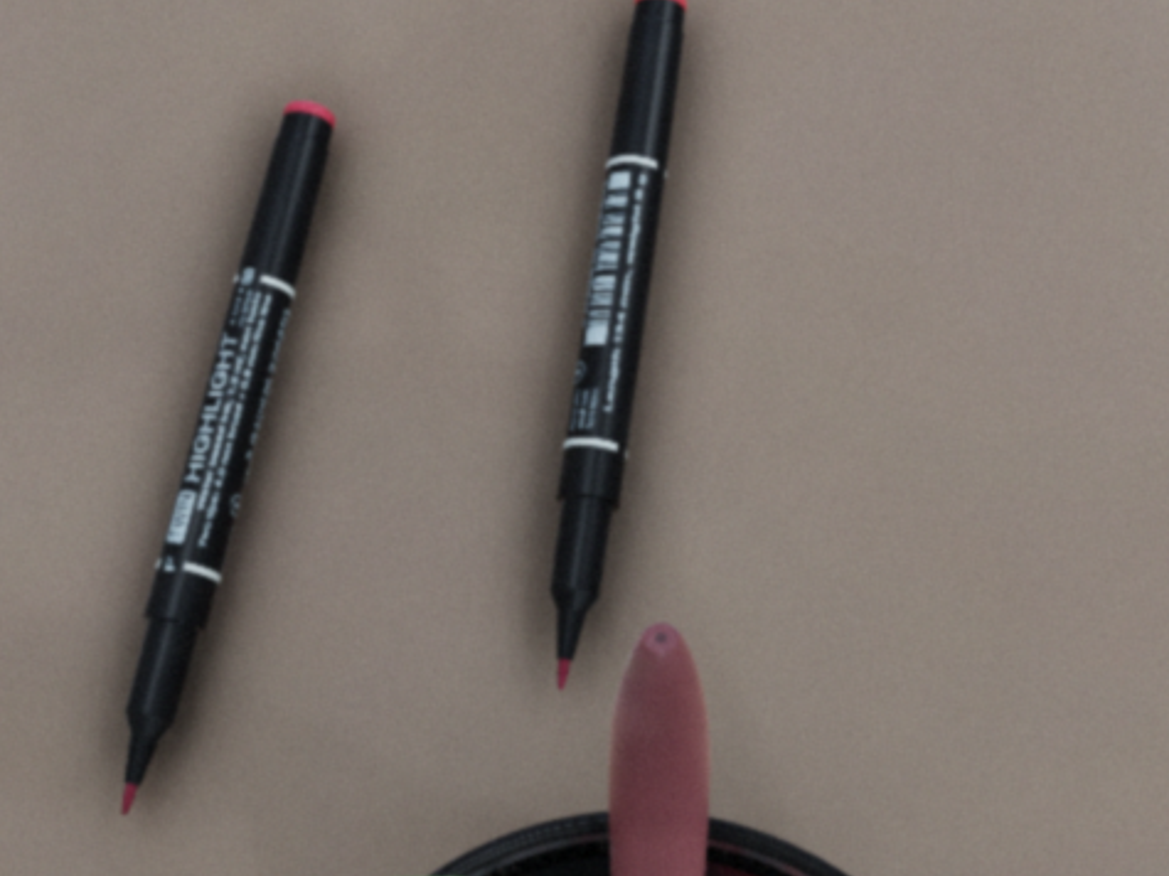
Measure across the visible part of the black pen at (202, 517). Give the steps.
Actual size: about 12.5 cm
Edges: (125, 814), (311, 101)
Size in the image = sqrt((311 - 125)^2 + (814 - 101)^2) = 737 px
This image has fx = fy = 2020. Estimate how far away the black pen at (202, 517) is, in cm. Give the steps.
Depth = focal length * actual size / size in the image = 2020 * 12.5 / 737 = 34.3 cm
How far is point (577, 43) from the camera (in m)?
0.36
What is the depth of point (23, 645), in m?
0.34
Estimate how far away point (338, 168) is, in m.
0.36
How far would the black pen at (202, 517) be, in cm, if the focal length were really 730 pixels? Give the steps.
Depth = focal length * actual size / size in the image = 730 * 12.5 / 737 = 12.4 cm
